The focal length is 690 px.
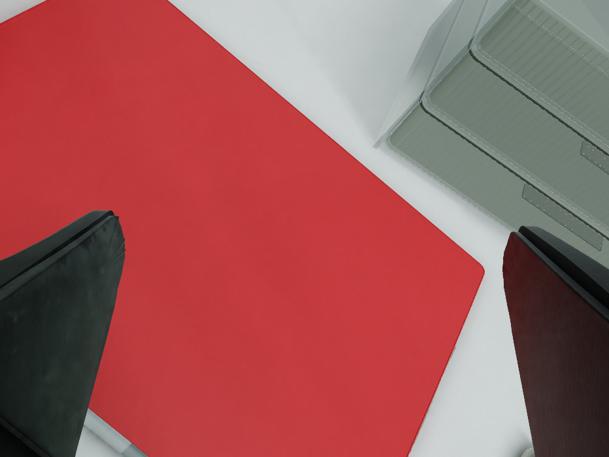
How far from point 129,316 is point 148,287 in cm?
1.8

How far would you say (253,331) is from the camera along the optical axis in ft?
1.159

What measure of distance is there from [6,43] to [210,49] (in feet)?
0.407

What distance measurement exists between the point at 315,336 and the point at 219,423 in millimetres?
73

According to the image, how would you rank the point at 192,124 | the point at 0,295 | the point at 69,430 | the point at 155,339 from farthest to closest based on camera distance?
the point at 192,124, the point at 155,339, the point at 69,430, the point at 0,295

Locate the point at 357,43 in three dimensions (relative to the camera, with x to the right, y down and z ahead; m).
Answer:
(0.041, -0.141, 0.518)

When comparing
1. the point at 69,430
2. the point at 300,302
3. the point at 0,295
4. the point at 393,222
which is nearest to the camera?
the point at 0,295

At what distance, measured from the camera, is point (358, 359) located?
37.4 centimetres

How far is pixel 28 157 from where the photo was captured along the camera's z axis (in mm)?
343

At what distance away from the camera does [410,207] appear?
457mm

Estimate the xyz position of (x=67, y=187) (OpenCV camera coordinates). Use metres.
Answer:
(-0.118, -0.021, 0.345)

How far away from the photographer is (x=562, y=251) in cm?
12.6

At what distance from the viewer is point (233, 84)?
0.437 metres

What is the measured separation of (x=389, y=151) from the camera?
1.572 feet

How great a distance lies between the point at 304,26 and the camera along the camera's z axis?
0.500 metres

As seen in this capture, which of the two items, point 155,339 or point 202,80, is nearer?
point 155,339

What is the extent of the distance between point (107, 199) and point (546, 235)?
0.858ft

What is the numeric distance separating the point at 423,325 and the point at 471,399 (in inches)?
2.12

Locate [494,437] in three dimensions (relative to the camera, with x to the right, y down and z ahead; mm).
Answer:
(112, 123, 408)

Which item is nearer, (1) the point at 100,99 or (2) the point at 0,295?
(2) the point at 0,295

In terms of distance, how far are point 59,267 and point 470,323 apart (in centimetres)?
36.0

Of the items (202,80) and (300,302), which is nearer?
(300,302)

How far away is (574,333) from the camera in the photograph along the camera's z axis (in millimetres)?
111
